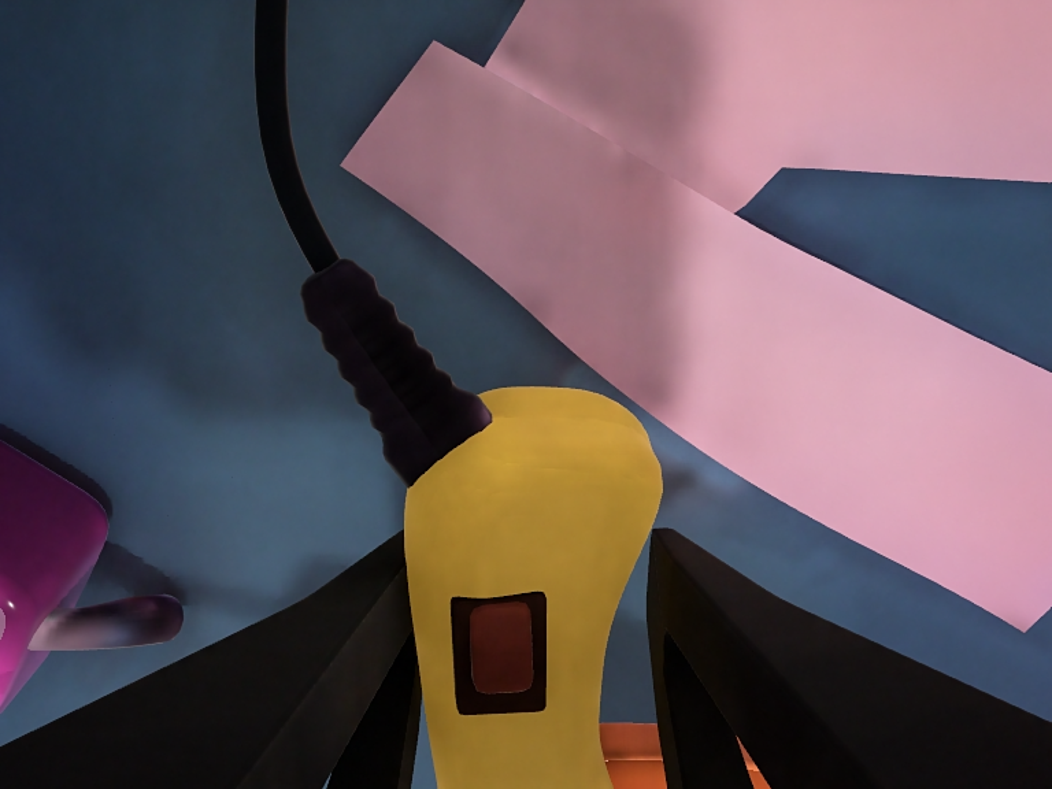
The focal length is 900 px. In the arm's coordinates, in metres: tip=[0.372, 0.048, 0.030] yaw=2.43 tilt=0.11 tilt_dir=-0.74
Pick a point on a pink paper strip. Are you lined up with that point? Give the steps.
Pink paper strip: pixel (945, 492)
Going straight down, the gripper lands at: (562, 423)
Offset right in the picture ≈ 0.068 m
Offset up in the picture ≈ -0.009 m
Picture right, in the arm's axes = (cos(yaw), sin(yaw)) = (cos(2.43), sin(2.43)) = (-0.757, 0.653)
Picture up, in the arm's axes = (-sin(yaw), cos(yaw)) = (-0.653, -0.757)
Move = offset right × picture right + offset up × picture up = 0.068 × (-0.757, 0.653) + (-0.009) × (-0.653, -0.757) = (-0.046, 0.051) m
Goal = tip + move = (0.372, 0.048) + (-0.046, 0.051) = (0.326, 0.099) m
Length of the move = √((-0.046)² + 0.051²) = 0.069 m
Lined up (within 0.02 m)? 0.069 ≥ 0.02, so no
